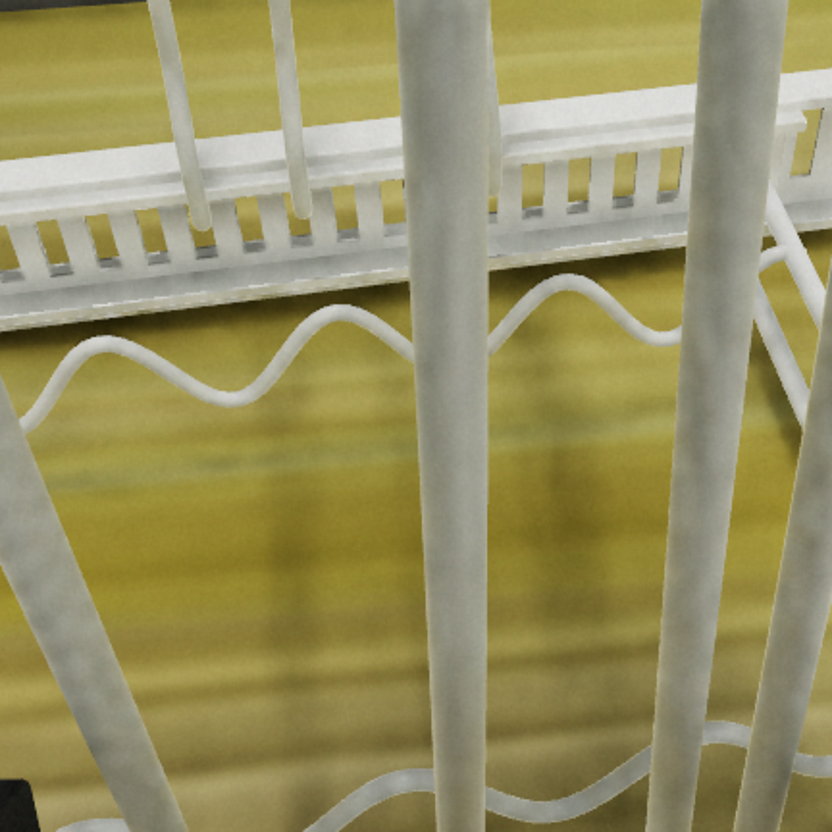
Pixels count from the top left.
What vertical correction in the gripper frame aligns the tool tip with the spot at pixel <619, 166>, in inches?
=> 0.6 inches down
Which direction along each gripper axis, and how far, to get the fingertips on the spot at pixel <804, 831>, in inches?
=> 2.1 inches right, 2.8 inches down, 2.6 inches forward
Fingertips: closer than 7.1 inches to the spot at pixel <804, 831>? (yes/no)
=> yes
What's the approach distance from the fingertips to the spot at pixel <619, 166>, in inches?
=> 8.9 inches
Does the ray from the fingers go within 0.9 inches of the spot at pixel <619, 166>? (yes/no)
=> no
